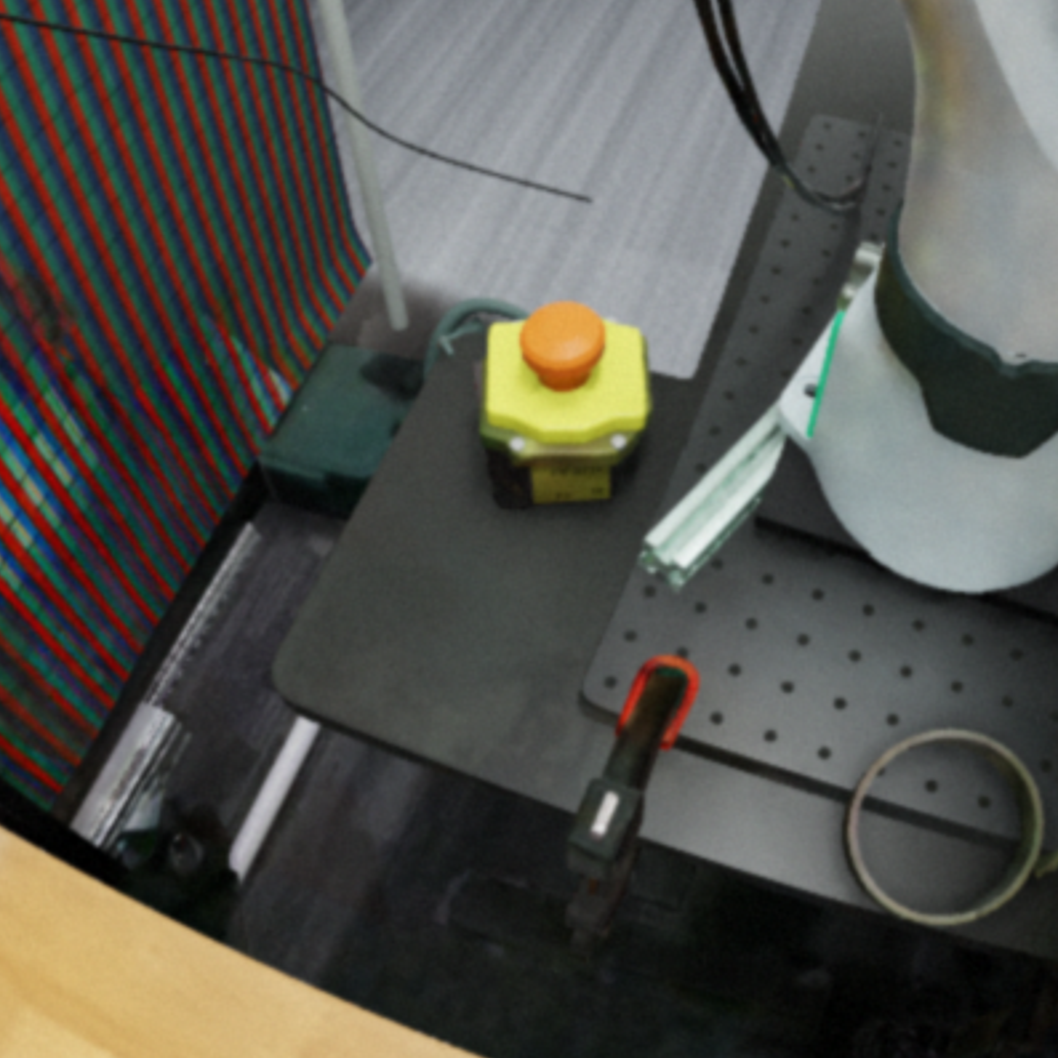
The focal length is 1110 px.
Test: the stop button at x=582, y=409 width greater than 6 centimeters? True or false?
true
distance camera the wide hollow ring at x=1032, y=848
38 centimeters
How much is the distance from the stop button at x=582, y=409 to the wide hollow ring at x=1032, y=848?
29 centimeters
